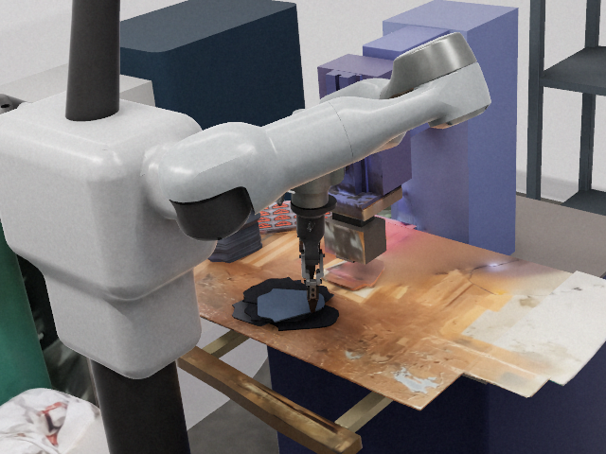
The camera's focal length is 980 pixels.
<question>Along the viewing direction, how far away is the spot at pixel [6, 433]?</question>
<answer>2.73 metres</answer>
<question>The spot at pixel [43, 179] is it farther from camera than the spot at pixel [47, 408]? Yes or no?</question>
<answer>no</answer>
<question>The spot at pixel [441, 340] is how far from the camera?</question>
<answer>1.63 metres</answer>
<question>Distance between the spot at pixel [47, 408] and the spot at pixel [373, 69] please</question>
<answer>1.65 metres</answer>
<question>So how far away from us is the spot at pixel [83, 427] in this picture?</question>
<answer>2.81 metres</answer>
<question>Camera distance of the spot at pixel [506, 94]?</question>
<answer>1.95 metres</answer>
